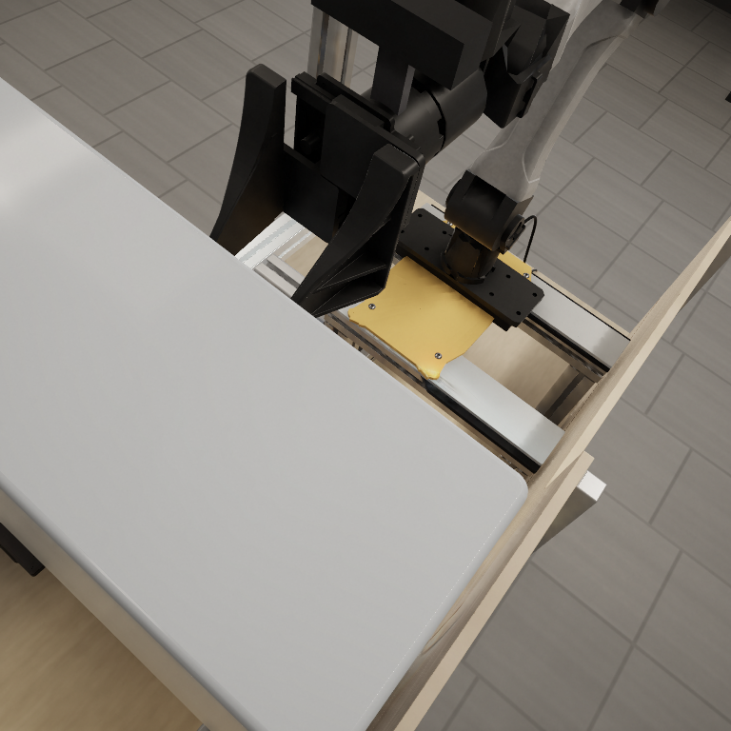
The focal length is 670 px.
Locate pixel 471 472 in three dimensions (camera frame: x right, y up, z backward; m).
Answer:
(0.045, -0.045, -0.283)

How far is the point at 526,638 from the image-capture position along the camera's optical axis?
1.583 meters

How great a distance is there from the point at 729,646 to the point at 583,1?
5.509 feet

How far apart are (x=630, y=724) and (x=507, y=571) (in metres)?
1.341

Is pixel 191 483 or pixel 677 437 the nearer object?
pixel 191 483

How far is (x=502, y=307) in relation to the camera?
814 mm

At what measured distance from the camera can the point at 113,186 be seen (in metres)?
0.335

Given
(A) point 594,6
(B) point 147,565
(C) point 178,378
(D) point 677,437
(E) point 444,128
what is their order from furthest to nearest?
(D) point 677,437
(A) point 594,6
(E) point 444,128
(C) point 178,378
(B) point 147,565

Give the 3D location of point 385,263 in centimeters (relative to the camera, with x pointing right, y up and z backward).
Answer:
(1.2, 6.0, -39.3)

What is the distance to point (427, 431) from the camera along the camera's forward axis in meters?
0.290

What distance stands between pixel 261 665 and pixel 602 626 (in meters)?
1.611

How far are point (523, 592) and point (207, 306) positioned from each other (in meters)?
1.525

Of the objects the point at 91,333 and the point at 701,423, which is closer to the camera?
the point at 91,333

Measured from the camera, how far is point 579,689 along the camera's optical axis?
5.055 ft

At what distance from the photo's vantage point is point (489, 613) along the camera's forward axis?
45.0 centimetres

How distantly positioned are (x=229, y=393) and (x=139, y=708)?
0.622 meters

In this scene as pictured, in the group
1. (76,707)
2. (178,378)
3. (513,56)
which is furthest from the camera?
(76,707)

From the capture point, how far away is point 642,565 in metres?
1.727

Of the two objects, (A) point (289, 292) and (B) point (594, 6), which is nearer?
(B) point (594, 6)

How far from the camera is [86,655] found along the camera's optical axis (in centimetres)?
76.6

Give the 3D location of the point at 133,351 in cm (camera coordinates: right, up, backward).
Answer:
(-9.9, 0.6, -28.8)

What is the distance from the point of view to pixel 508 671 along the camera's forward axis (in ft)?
5.042

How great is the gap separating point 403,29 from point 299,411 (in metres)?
0.190
